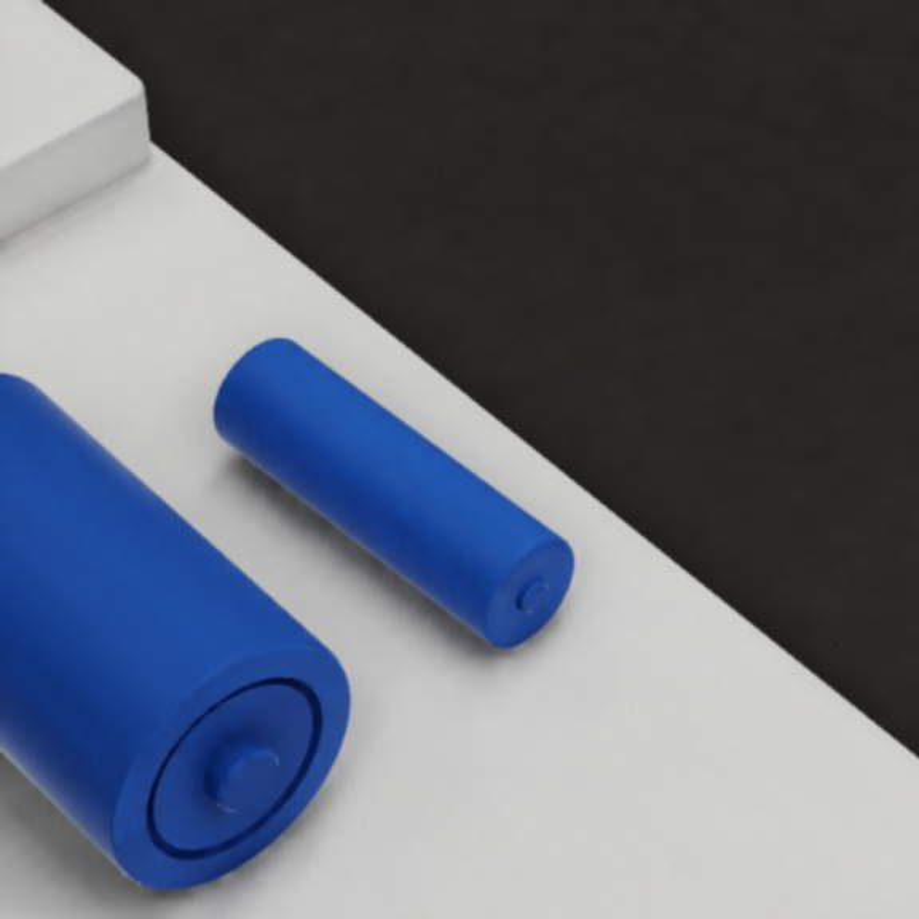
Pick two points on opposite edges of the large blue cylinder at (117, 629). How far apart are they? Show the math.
True span ≈ 3.3 cm
Edge pixels: (4, 756), (202, 536)
Apparent span = √((202 - 4)² + (756 - 536)²) = 296 px
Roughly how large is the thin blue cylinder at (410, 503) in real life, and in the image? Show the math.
True span ≈ 5.1 cm
Edge pixels: (232, 367), (555, 613)
Apparent span = √((555 - 232)² + (613 - 367)²) = 406 px
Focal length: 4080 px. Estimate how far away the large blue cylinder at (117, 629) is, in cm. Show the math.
Distance from the camera = focal length × true span / apparent span = 4080 × 3.3 / 296 = 45.5 cm
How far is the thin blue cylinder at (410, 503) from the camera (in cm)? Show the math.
Distance from the camera = focal length × true span / apparent span = 4080 × 5.1 / 406 = 51.3 cm
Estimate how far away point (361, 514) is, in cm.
48.9
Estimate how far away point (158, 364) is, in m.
0.523
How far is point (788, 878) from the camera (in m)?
0.463
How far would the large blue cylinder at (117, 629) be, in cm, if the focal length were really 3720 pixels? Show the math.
Distance from the camera = focal length × true span / apparent span = 3720 × 3.3 / 296 = 41.5 cm
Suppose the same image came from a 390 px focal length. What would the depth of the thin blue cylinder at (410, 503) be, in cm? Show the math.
Distance from the camera = focal length × true span / apparent span = 390 × 5.1 / 406 = 4.9 cm
